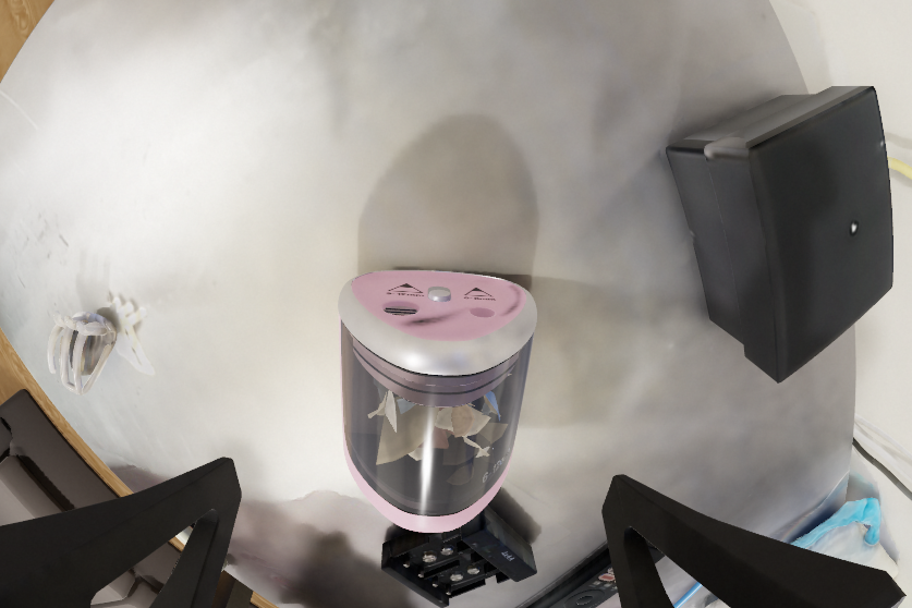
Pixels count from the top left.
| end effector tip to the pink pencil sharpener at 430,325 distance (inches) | 2 |
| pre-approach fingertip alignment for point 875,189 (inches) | right by 8 / up by 3 |
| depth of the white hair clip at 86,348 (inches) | 7 |
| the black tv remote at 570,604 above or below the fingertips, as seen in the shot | below |
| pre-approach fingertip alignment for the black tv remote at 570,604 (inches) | right by 4 / down by 9 |
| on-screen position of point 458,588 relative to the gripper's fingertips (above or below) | below |
